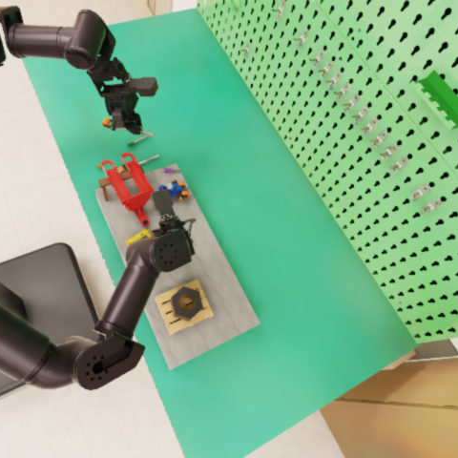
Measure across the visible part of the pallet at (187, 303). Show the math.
Physical size ≈ 14.3 cm
Endpoints: (162, 316), (205, 296)
Size in pixels = √((205 - 162)² + (316 - 296)²) = 47 px
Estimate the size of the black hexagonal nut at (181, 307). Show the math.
Physical size ≈ 10.3 cm
Endpoints: (173, 316), (198, 291)
Size in pixels = √((198 - 173)² + (316 - 291)²) = 35 px
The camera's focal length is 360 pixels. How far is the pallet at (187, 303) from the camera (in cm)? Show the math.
Distance from the camera = focal length × physical size / size in pixels = 360 × 14.3 / 47 = 109.5 cm
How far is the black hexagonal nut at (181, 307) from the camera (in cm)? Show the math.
Distance from the camera = focal length × physical size / size in pixels = 360 × 10.3 / 35 = 105.9 cm
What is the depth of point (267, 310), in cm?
123.2
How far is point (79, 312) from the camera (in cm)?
167.0
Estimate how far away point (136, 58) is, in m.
1.61
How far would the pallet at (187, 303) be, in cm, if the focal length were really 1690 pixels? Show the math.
Distance from the camera = focal length × physical size / size in pixels = 1690 × 14.3 / 47 = 514.2 cm
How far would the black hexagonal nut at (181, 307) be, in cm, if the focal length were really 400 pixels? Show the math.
Distance from the camera = focal length × physical size / size in pixels = 400 × 10.3 / 35 = 117.7 cm
